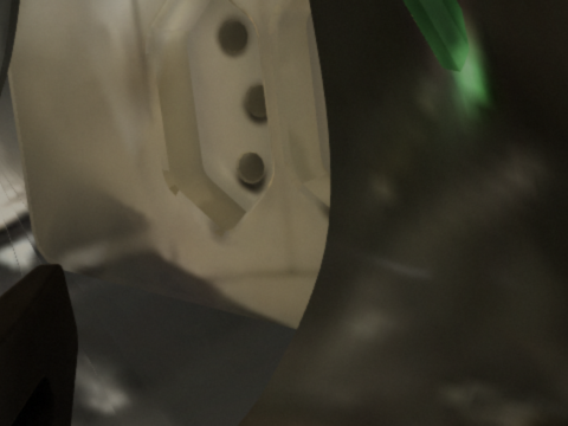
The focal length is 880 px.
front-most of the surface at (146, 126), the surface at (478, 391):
the surface at (478, 391)
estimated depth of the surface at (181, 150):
0.126 m
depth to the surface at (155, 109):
0.122 m
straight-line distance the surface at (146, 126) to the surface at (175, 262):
0.020 m
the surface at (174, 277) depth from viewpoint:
0.126 m
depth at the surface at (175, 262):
0.125 m
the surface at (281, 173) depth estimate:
0.114 m
